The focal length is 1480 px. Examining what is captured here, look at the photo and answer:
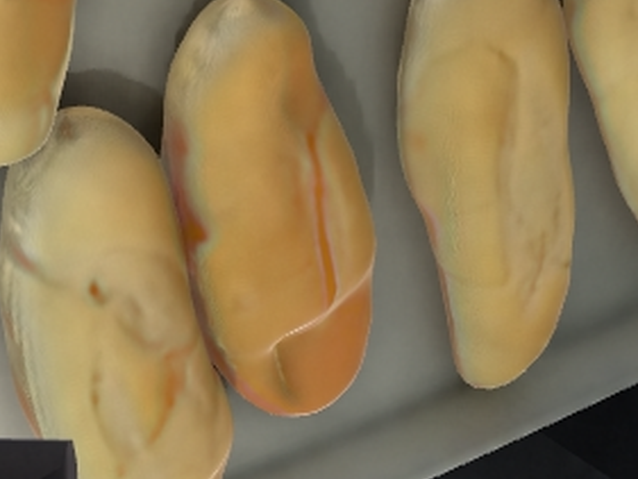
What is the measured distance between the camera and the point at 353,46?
45.9 centimetres

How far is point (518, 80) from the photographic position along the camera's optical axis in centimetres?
45.9

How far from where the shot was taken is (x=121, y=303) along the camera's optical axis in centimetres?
40.1

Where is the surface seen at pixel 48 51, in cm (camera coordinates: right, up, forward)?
(-6.8, 4.8, 37.2)

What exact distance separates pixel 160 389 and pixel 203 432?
0.070ft

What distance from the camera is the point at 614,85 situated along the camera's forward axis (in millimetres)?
504

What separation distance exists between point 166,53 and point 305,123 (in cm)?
4.5

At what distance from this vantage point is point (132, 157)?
15.63 inches

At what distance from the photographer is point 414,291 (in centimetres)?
50.9

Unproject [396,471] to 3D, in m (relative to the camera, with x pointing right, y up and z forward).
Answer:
(0.026, -0.079, 0.505)

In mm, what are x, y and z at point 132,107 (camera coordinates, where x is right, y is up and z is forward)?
(-53, 38, 423)

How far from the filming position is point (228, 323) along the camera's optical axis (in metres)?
0.43

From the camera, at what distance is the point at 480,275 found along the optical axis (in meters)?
0.49

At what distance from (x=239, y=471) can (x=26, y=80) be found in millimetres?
177

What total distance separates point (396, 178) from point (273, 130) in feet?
0.27

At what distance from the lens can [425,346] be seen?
20.49 inches

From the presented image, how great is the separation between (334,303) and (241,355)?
0.03 meters

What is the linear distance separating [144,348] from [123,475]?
0.04m
